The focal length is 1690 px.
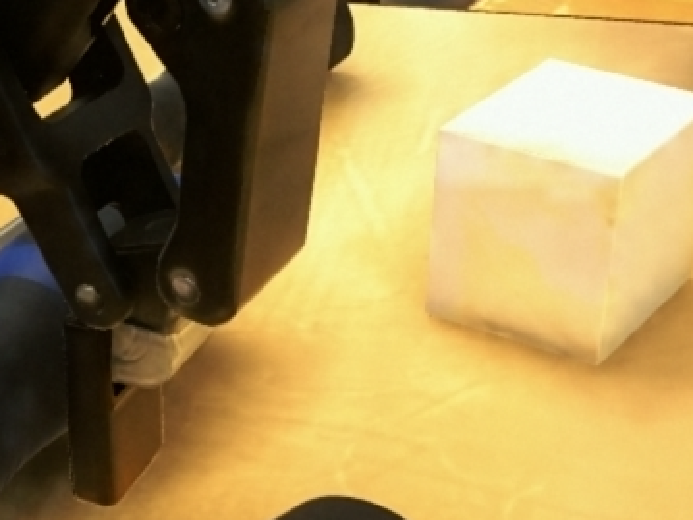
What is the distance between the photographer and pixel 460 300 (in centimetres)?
37.6

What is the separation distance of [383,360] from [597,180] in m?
0.06

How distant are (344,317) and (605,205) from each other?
0.07 meters

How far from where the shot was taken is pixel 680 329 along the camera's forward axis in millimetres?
379

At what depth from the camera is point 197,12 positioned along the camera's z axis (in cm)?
23.9

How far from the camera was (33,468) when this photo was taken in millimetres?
327

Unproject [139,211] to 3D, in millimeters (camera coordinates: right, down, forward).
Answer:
(-35, -8, 288)

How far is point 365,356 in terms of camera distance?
1.202ft

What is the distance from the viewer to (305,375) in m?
0.36

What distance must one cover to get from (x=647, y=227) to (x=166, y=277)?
14.0cm

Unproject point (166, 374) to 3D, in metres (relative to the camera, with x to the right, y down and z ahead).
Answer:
(-0.029, 0.019, 0.278)

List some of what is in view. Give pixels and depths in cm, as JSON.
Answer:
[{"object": "white block", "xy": [564, 200], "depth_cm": 35.3}]

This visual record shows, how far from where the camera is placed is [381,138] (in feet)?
1.55

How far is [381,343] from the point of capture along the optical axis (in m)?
0.37
